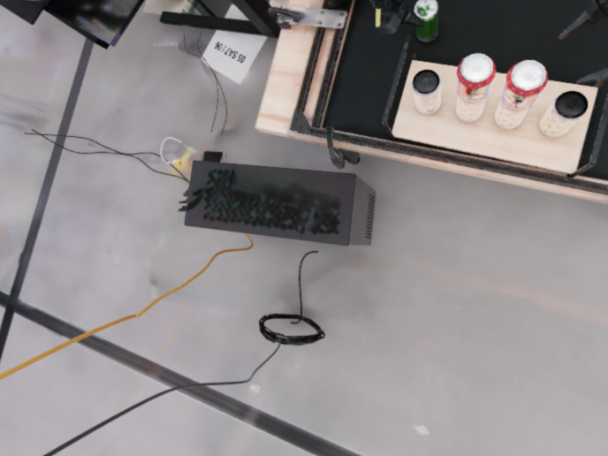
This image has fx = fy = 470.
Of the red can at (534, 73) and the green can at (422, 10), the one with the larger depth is the green can.
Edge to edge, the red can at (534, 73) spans 7 cm.
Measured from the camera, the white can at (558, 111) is 91 cm away.
